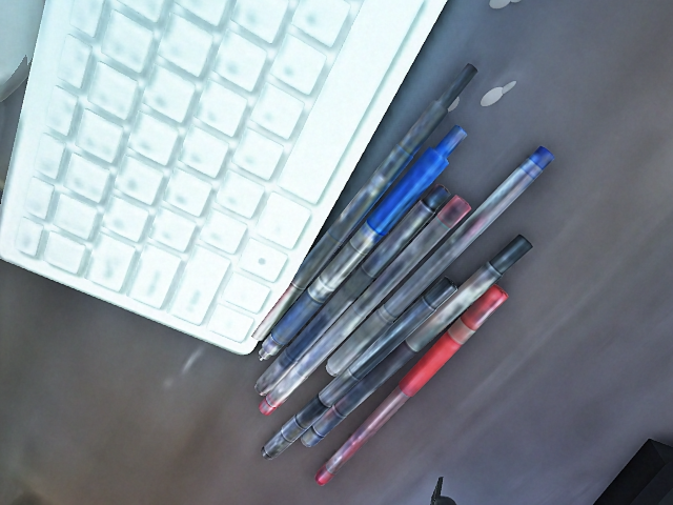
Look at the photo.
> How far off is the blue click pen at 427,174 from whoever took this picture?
roughly 197 millimetres
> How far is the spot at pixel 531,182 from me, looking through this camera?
roughly 197 millimetres
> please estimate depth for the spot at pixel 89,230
roughly 211 millimetres
